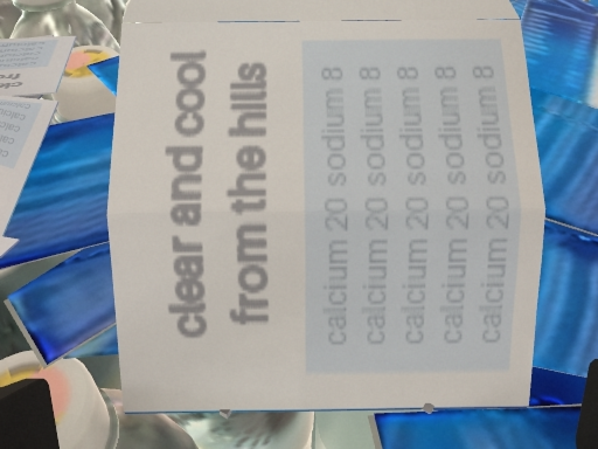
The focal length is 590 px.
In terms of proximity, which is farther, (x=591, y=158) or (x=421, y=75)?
(x=591, y=158)

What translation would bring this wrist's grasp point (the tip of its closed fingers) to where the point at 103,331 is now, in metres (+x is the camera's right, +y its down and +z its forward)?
(-0.045, -0.002, 0.050)

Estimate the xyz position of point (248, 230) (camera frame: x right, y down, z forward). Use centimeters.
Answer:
(-0.6, 0.1, 7.4)

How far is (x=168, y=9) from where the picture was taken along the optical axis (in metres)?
0.083

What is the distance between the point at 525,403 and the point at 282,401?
32 millimetres

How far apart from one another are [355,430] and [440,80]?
113 mm

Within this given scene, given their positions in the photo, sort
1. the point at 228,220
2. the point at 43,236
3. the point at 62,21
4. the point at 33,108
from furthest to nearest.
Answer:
the point at 62,21, the point at 33,108, the point at 43,236, the point at 228,220

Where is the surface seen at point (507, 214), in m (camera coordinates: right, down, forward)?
(0.026, -0.001, 0.073)

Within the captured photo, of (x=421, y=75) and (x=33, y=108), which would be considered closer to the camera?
(x=421, y=75)

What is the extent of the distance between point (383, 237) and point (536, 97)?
110mm

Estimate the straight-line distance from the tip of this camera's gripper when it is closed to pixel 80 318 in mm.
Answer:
72

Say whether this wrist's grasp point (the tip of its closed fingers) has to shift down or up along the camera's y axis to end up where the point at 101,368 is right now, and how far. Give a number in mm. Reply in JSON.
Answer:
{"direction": "down", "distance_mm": 22}

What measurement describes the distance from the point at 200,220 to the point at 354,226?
0.75 inches

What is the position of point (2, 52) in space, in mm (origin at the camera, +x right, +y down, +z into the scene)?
(-94, -55, 188)

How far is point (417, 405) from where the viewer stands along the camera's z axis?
0.079 meters

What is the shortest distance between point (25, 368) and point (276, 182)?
0.084 m

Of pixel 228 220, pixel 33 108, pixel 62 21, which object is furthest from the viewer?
pixel 62 21

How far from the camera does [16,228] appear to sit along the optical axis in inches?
5.49

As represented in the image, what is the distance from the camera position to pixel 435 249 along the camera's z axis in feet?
0.244

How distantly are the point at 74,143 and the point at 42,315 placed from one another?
2.03 inches

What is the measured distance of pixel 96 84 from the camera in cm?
20.5

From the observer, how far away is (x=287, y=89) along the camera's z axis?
0.255 ft

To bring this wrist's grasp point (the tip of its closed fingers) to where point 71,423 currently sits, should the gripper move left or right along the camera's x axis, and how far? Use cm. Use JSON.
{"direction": "left", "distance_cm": 4.7}

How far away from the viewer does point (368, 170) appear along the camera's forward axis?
75 mm

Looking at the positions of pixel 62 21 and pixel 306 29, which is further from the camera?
pixel 62 21

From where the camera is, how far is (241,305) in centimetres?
7.6

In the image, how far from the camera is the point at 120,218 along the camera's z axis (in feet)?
0.240
